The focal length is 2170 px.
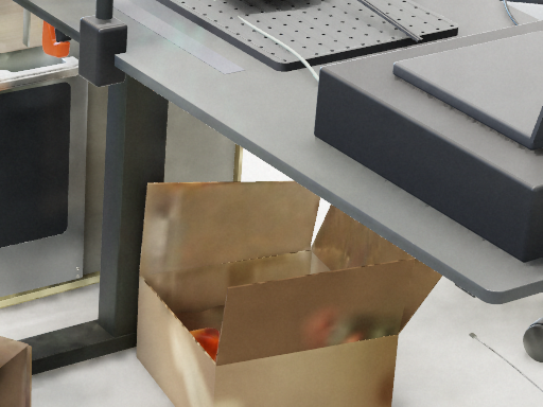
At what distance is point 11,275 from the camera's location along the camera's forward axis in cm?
354.2

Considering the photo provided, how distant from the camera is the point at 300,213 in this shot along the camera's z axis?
3.455 m

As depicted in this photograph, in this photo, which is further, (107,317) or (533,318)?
(533,318)

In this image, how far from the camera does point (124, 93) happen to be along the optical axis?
3.246 metres

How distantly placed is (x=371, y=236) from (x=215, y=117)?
85.8cm

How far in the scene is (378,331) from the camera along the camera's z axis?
127.91 inches

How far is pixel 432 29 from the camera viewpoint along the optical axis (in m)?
2.860

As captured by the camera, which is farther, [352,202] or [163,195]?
[163,195]

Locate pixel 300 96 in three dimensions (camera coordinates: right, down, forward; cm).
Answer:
(3.6, -13.0, 265.0)

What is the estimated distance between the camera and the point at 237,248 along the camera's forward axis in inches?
135.49

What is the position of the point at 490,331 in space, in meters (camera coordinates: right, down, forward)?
(0.364, 0.212, 3.609)

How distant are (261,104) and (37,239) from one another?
1.010 metres

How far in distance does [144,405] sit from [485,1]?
83.0 centimetres

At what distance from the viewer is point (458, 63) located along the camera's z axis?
250.3cm

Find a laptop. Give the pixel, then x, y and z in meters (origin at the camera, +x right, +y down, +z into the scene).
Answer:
[507, 75], at (0.269, -0.146, 2.479)

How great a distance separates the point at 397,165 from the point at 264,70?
352mm

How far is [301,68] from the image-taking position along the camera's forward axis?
273.3 cm

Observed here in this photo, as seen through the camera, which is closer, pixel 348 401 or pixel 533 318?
pixel 348 401
